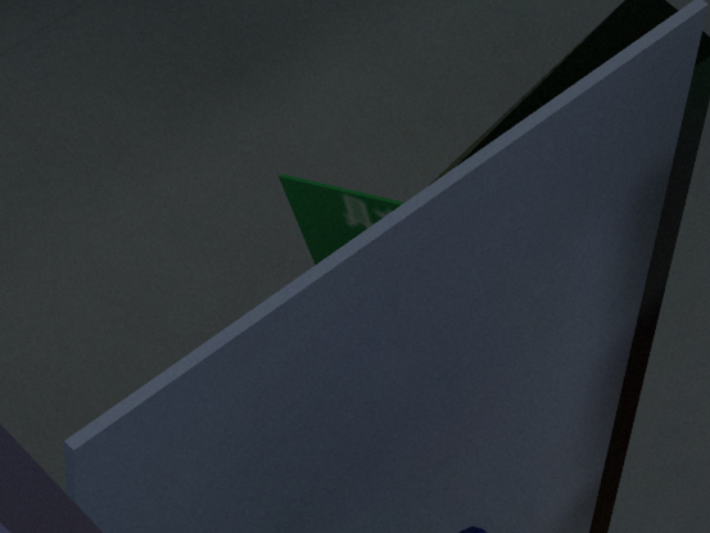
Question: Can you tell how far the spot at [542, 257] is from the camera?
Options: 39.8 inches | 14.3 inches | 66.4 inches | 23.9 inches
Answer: 39.8 inches

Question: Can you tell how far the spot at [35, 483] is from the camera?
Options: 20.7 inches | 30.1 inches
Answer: 30.1 inches

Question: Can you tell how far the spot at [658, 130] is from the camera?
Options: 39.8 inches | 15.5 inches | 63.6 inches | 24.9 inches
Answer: 39.8 inches

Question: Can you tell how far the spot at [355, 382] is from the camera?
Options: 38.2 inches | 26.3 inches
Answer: 38.2 inches

